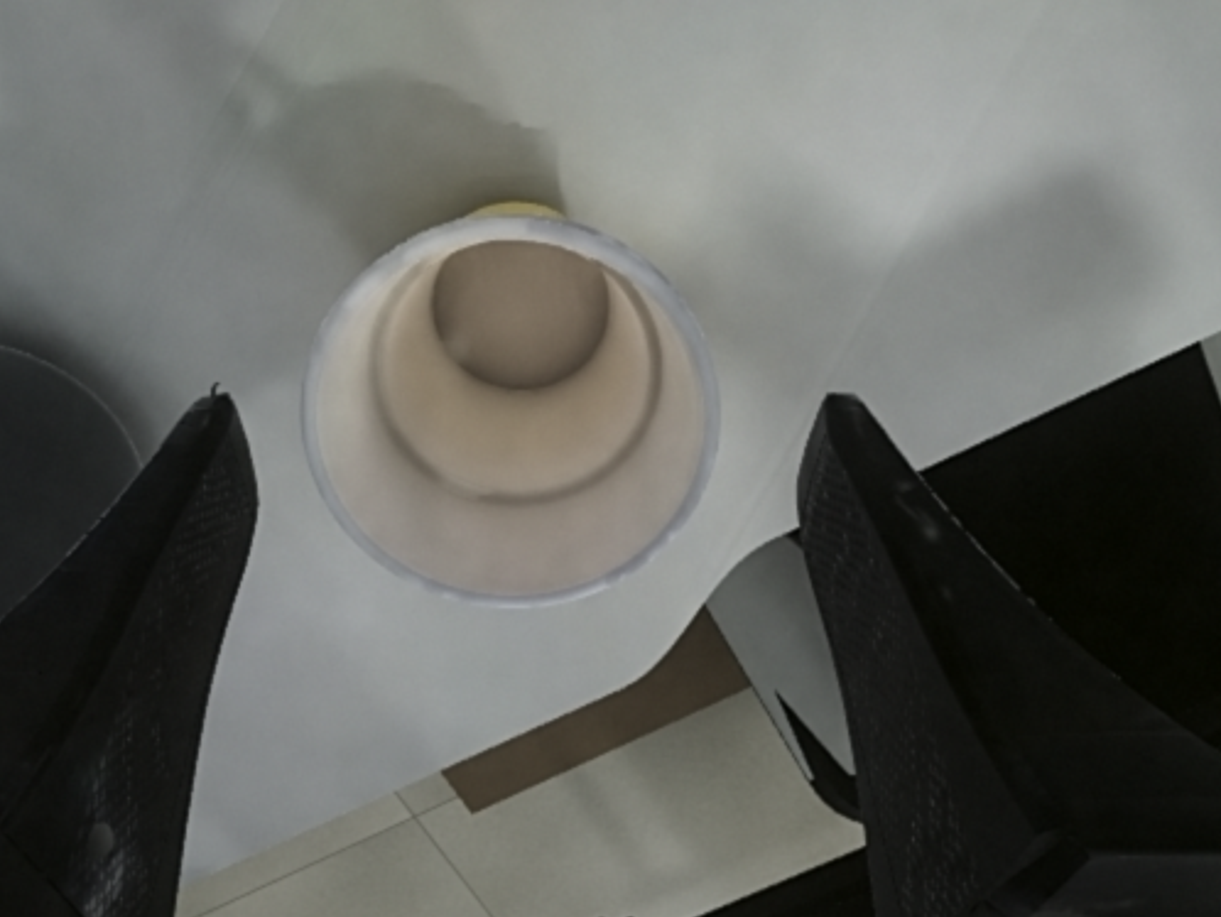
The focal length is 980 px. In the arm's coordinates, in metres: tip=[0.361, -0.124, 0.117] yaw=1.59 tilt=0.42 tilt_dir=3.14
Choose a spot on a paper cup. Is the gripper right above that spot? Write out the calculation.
Paper cup: at (516, 339)
Going straight down, the gripper lands at: (525, 269)
Offset right in the image ≈ -0.002 m
Offset up in the image ≈ -0.018 m
Image right, in the arm's axes = (cos(yaw), sin(yaw)) = (cos(1.59), sin(1.59)) = (-0.019, 1.000)
Image up, in the arm's axes = (-sin(yaw), cos(yaw)) = (-1.000, -0.019)
Move = offset right · image right + offset up · image up = -0.002 · (-0.019, 1.000) + (-0.018) · (-1.000, -0.019) = (0.018, -0.002) m
Goal = tip + move = (0.361, -0.124) + (0.018, -0.002) = (0.379, -0.126) m
Distance to move = √(0.018² + (-0.002)²) = 0.018 m
Lined up (within 0.02 m)? 0.018 < 0.02, so yes
